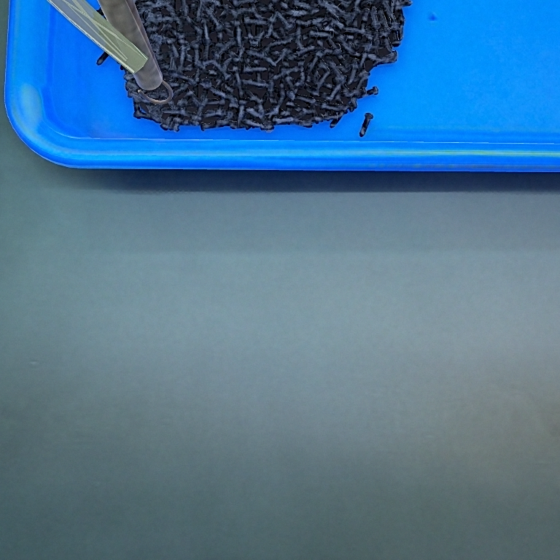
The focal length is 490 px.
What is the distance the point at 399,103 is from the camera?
20.4 cm

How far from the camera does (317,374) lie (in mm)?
192

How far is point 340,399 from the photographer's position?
192 mm

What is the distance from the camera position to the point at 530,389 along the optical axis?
19.6cm

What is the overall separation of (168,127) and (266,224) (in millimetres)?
55

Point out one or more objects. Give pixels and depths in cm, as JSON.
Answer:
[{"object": "pale green strip", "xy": [127, 39], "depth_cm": 11.7}]

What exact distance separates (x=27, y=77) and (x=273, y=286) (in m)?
0.115

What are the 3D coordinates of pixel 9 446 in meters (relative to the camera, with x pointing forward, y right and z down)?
(0.182, -0.102, 0.062)

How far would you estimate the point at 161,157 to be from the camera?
16.8cm

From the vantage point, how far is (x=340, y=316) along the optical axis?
19.5 cm

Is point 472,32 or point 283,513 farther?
point 472,32

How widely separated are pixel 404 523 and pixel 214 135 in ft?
0.559

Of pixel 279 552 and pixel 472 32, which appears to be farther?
pixel 472 32

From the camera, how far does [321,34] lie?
18.9cm

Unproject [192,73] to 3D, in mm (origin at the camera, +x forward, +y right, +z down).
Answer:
(191, -35, -81)

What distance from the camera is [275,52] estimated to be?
0.620 feet

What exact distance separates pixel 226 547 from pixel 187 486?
27 mm
